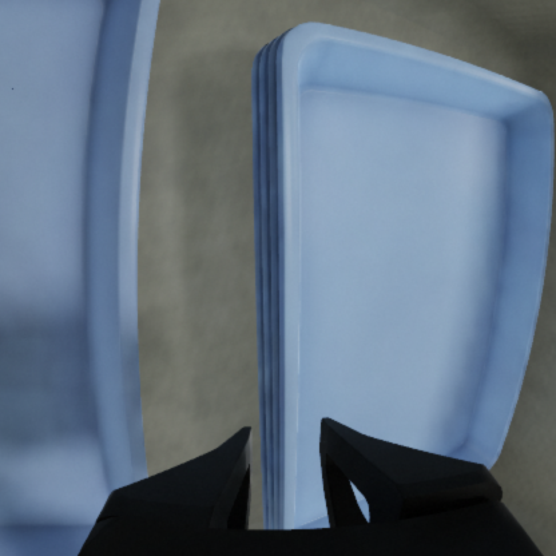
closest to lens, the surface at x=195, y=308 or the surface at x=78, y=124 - The surface at x=78, y=124.
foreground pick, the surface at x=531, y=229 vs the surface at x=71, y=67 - The surface at x=71, y=67.
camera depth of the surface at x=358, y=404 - 21.1 centimetres.
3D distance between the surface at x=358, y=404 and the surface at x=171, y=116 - 17.8 centimetres.
